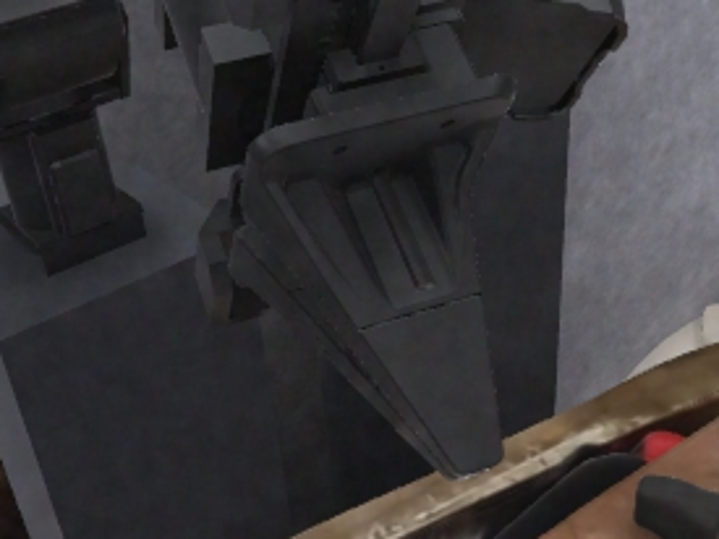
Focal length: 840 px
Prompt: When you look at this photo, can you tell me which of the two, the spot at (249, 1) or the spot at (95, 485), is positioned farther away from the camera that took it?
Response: spot at (95, 485)

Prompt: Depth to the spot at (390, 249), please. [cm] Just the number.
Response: 17.9

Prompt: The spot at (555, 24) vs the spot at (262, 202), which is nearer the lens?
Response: spot at (262, 202)

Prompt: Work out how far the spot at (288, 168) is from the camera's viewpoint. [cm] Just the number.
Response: 16.6

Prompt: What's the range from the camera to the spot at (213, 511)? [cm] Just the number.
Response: 51.1

